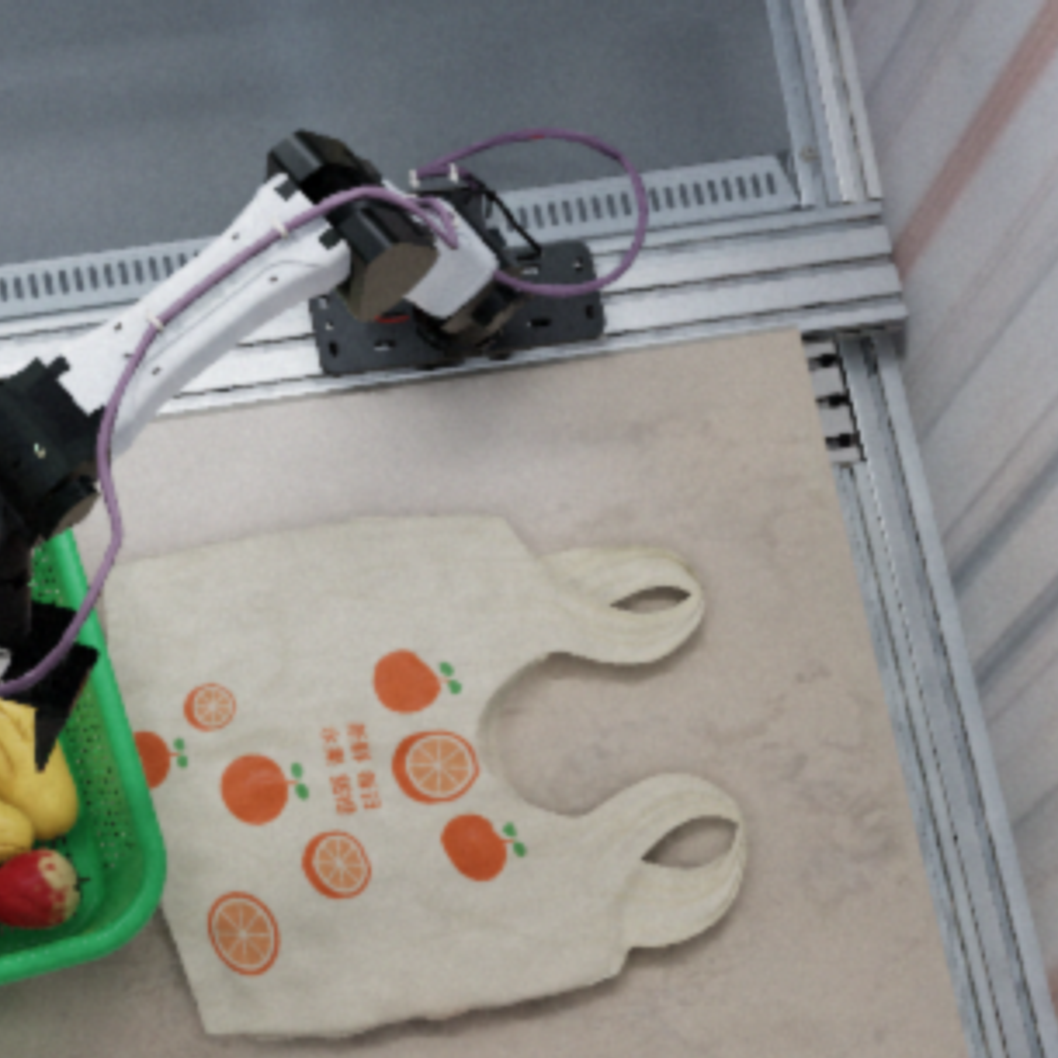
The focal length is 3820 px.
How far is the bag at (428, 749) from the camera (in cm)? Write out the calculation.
Physical size ≈ 34.2 cm
Endpoints: (387, 517), (475, 1009)
Size in the image = √((475 - 387)² + (1009 - 517)²) = 500 px
Depth = focal length × physical size / size in the image = 3820 × 34.2 / 500 = 261.3 cm
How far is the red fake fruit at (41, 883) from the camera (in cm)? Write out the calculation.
Physical size ≈ 5.6 cm
Endpoints: (3, 922), (65, 860)
Size in the image = √((65 - 3)² + (922 - 860)²) = 88 px
Depth = focal length × physical size / size in the image = 3820 × 5.6 / 88 = 243.1 cm
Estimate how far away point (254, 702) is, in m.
2.531
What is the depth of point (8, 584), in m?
2.230
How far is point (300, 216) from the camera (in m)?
2.167
